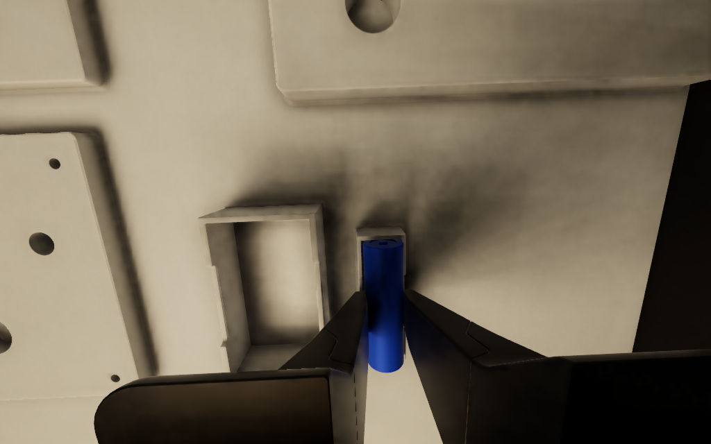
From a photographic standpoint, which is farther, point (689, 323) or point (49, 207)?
point (689, 323)

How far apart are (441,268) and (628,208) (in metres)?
0.081

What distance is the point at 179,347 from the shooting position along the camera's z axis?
118mm

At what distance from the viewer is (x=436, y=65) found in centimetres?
8.3

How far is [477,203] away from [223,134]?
104 mm

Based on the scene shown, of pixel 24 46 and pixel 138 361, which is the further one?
pixel 138 361

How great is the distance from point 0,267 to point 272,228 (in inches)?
4.09

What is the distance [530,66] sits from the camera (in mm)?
84

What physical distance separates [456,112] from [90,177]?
138 millimetres

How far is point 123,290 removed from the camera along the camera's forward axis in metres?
0.106

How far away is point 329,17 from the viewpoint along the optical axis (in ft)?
0.260

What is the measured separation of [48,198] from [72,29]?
2.29 inches

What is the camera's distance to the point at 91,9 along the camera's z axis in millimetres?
89

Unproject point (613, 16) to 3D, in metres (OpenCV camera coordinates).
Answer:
(0.080, -0.064, 0.081)

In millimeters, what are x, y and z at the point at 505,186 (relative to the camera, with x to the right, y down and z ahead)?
(61, -14, 105)

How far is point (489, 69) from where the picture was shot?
0.274 feet

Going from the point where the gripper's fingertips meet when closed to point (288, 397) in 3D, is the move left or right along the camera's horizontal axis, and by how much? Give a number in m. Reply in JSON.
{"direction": "left", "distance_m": 0.018}

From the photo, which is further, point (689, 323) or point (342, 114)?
point (689, 323)

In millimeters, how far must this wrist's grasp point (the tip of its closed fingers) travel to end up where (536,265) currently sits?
70

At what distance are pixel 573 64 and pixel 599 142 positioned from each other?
1.47 inches

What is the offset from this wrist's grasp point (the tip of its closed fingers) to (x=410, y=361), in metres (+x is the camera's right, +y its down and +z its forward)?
(0.016, 0.032, 0.017)

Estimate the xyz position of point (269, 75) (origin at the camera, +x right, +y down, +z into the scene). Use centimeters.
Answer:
(-3.2, -5.3, 9.5)

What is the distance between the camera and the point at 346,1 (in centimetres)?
8.3

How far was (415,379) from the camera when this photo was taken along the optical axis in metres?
0.124

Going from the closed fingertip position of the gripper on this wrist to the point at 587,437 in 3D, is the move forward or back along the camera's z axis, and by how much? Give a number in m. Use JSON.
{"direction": "back", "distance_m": 0.072}
